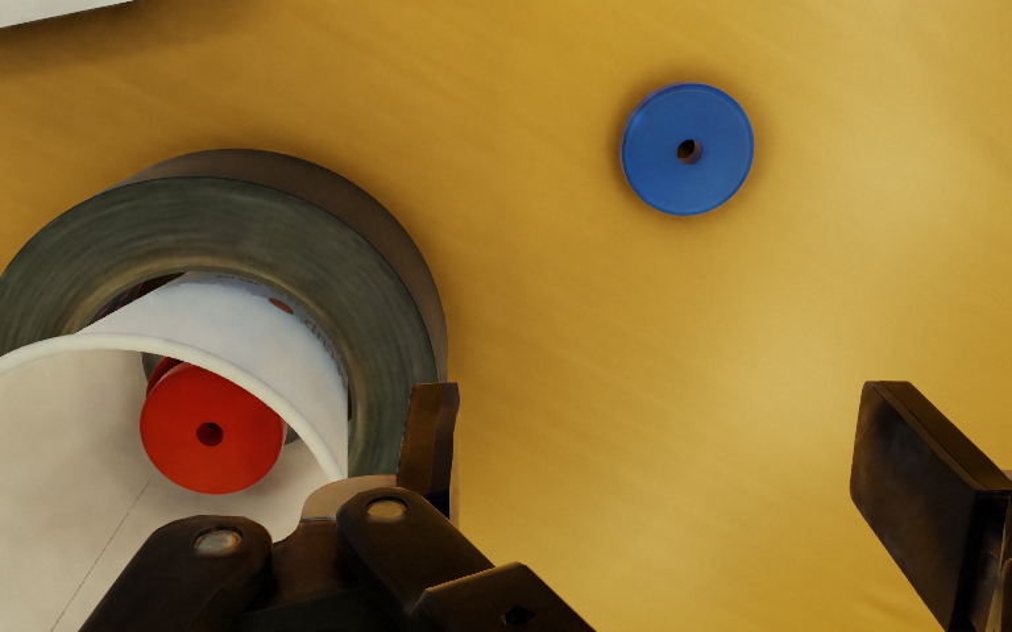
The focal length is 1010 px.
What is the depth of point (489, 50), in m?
0.28
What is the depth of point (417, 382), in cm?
26.1
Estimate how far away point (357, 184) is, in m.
0.29
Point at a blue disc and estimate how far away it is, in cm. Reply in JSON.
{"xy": [730, 162], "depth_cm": 28.2}
